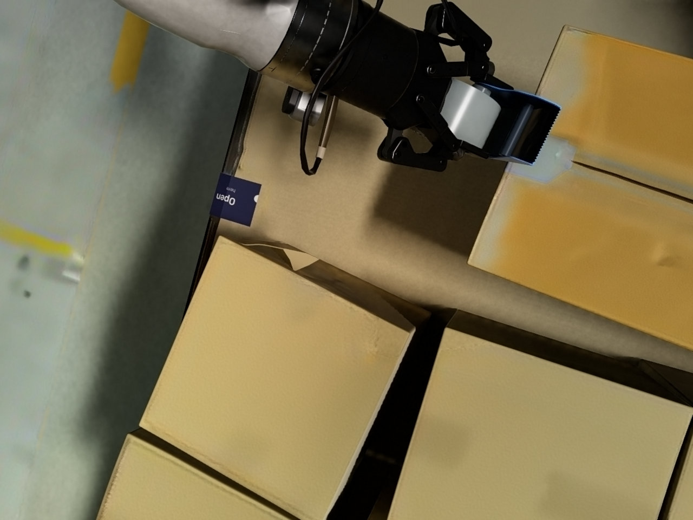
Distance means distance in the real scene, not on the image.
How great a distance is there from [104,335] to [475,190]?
5.378 feet

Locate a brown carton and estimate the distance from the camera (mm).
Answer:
(287, 400), 688 mm

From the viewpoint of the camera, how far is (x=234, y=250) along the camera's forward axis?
70.3 cm

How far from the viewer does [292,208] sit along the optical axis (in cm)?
94.5

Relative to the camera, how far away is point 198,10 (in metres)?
0.386

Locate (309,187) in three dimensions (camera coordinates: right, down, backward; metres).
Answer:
(-0.059, -0.117, -0.938)

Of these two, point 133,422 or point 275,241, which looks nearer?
point 275,241

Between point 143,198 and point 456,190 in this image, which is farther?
point 143,198

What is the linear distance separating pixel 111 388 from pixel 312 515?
160.5cm

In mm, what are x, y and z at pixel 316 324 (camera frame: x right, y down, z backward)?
(-35, 75, -679)

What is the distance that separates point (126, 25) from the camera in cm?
206.7

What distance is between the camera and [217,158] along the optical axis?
77.88 inches

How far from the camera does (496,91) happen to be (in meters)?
0.542

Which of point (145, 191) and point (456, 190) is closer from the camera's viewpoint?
point (456, 190)

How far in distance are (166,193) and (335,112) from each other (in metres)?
1.664

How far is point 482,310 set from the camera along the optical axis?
87.4 centimetres

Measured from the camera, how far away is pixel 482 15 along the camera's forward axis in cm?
87.5

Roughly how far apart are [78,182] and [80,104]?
281mm
